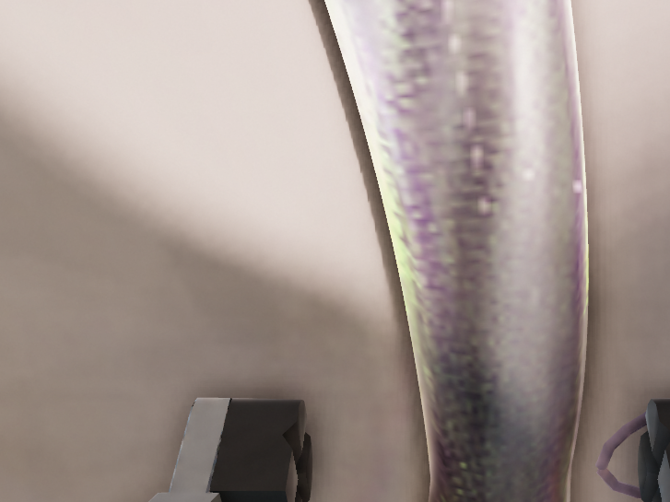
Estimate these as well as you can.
Query: How much does the wrist need to advance for the fingertips to be even with point column 30, row 293? [millimeters] Leave out the unit.
Result: 19
Query: Q: lateral offset of point column 30, row 293 from the end effector's fingertips. [millimeters]
Result: left by 68
